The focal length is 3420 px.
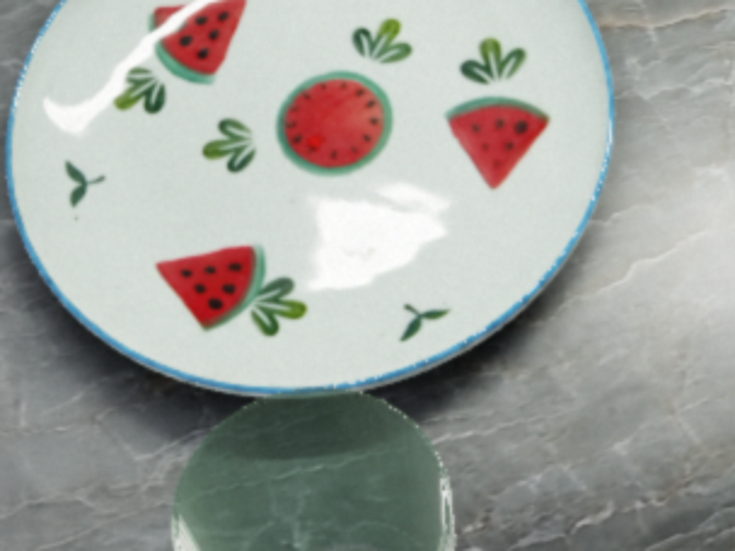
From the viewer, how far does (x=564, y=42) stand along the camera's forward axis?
3.814ft

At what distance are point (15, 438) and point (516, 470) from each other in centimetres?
16.6

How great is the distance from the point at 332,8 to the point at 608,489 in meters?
0.208

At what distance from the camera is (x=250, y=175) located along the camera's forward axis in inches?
45.63

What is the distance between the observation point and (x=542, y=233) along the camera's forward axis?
113.0 centimetres

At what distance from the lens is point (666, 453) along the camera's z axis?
3.596ft

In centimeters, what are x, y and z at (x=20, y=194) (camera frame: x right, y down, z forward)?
(-11.7, -2.7, 115.2)

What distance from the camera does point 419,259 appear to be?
113.5 cm

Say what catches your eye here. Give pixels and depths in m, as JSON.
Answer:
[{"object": "white plate", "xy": [250, 238], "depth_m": 1.147}]

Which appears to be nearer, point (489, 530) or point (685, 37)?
point (489, 530)

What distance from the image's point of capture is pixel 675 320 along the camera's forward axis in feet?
3.671

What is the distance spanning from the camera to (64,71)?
46.51 inches

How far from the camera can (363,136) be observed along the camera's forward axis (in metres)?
1.161

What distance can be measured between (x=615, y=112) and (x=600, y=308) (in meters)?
0.076

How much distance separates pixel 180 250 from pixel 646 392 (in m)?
0.165

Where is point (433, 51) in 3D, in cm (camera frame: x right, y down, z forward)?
(2.3, -7.7, 117.4)
